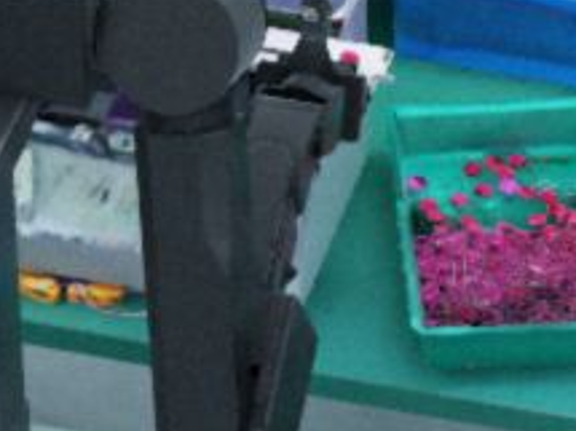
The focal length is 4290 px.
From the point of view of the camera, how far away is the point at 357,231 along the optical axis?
170.92 inches

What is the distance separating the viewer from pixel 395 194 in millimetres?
4289

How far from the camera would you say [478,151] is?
4.426m

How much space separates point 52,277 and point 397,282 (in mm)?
344

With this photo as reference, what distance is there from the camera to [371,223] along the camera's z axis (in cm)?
435.2

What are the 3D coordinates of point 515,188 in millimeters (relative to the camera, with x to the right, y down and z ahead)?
(233, -27, 4383)

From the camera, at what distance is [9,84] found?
3630mm

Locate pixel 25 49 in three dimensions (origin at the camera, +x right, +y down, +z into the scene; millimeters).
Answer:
(-220, -139, 3602)

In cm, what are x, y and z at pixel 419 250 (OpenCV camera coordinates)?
(13.2, 3.5, 430.6)

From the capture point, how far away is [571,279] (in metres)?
4.260

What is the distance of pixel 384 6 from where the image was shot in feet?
15.238

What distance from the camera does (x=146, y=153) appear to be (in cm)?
361.7

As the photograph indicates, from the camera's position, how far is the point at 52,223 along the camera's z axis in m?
4.230
